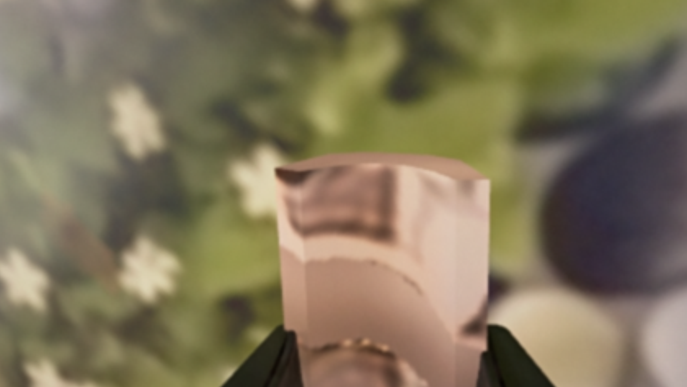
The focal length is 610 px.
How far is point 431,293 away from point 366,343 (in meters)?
0.015

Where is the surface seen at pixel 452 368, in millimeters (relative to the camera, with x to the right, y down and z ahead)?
(16, 25, 87)

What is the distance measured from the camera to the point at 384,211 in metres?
0.089

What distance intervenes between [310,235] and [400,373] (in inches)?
1.05

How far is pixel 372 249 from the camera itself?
0.300 ft

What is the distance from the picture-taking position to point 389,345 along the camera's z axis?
0.096m

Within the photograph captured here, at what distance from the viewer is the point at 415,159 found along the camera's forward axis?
89mm

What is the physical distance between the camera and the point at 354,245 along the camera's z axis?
91mm

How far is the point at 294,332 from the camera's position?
0.094 m

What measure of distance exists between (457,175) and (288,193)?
0.94 inches

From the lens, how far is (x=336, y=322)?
9.4 centimetres

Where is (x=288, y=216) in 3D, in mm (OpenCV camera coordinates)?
(-8, 4, 88)

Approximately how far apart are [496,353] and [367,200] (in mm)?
27

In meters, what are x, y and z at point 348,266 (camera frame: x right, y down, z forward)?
(0.001, 0.011, 0.092)

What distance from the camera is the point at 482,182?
78 mm

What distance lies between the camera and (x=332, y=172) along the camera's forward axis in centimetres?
8.7
